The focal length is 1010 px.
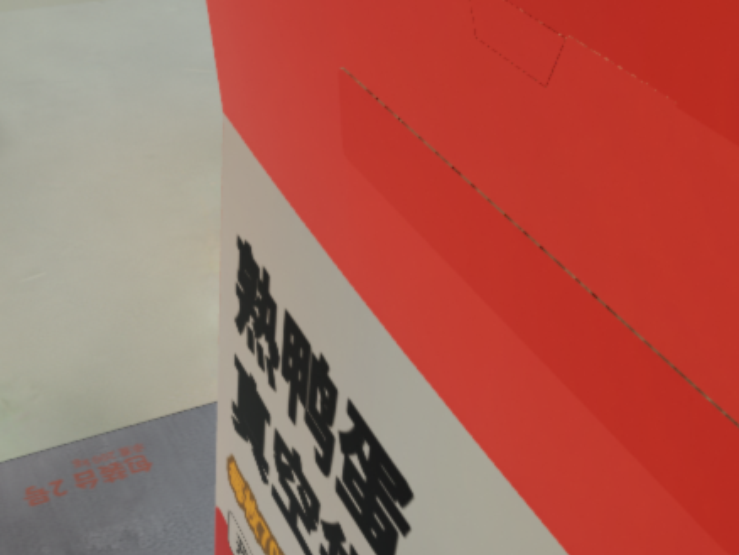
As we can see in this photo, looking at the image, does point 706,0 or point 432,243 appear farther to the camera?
point 432,243

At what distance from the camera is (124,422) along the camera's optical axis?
157.9 cm

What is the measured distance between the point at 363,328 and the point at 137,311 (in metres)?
1.66

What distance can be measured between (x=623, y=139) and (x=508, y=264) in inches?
1.45

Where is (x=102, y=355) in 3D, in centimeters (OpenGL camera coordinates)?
(-46.3, -13.4, -170.8)

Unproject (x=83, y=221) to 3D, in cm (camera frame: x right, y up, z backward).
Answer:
(-58.7, 11.5, -203.9)

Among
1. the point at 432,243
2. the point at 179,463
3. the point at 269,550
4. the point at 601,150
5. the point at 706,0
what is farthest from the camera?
the point at 179,463

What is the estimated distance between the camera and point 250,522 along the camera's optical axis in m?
0.33

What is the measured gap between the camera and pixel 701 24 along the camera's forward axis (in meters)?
0.10

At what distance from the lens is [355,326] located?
0.22m

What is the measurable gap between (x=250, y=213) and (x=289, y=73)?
65 millimetres

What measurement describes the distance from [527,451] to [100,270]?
182.7 centimetres

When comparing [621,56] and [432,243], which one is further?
[432,243]

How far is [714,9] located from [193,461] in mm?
408

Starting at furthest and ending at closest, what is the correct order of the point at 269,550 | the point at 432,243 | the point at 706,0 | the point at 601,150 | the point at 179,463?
the point at 179,463
the point at 269,550
the point at 432,243
the point at 601,150
the point at 706,0

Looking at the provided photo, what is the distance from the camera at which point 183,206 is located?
2.12m

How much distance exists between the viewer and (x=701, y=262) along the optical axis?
11.1cm

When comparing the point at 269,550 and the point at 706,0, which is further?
the point at 269,550

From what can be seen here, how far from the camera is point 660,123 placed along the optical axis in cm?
11.0

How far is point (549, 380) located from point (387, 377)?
0.06 metres

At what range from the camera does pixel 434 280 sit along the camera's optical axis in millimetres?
176

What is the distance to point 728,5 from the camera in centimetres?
9.7

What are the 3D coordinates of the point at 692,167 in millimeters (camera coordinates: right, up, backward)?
(33, 11, -108)
